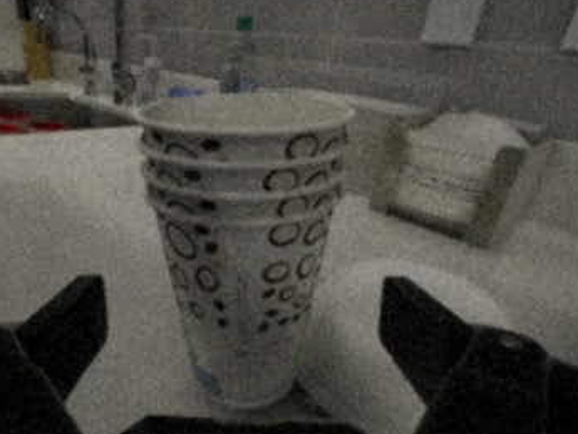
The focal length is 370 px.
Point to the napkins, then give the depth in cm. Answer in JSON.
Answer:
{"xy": [431, 176], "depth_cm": 45.0}

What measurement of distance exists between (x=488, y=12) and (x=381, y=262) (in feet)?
1.483

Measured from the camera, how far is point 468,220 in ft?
1.429

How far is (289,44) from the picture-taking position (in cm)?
73.4

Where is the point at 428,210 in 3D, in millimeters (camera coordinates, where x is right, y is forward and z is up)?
(154, 460, 6)

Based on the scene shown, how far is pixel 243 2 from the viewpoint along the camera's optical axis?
0.776 metres

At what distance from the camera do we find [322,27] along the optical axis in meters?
0.685

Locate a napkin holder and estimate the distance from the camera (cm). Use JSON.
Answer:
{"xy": [508, 181], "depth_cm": 40.2}

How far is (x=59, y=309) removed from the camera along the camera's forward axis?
81 millimetres

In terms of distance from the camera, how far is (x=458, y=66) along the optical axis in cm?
57.6

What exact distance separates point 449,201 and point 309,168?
1.157 feet

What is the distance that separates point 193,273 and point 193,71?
88.2 cm

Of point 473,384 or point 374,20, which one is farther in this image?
point 374,20

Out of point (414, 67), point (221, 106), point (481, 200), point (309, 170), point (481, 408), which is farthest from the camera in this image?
point (414, 67)

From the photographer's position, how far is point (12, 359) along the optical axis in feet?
0.186

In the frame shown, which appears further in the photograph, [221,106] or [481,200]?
[481,200]

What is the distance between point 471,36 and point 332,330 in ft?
1.665

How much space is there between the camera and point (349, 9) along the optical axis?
65.0cm

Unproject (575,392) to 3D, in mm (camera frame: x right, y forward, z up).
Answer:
(48, 71, -31)
